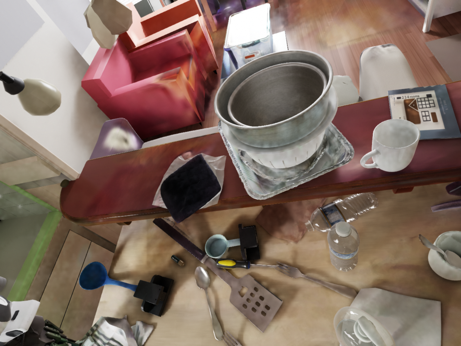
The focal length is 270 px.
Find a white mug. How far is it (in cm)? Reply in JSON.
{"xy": [399, 134], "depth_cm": 59.7}
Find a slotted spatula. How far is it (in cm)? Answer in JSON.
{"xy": [235, 300], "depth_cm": 71.4}
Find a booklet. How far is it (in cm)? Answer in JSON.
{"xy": [425, 100], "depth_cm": 68.5}
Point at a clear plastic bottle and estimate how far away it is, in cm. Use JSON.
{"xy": [343, 251], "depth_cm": 55.7}
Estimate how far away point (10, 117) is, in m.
1.677
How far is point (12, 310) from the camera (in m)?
0.612
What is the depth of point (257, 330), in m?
0.660
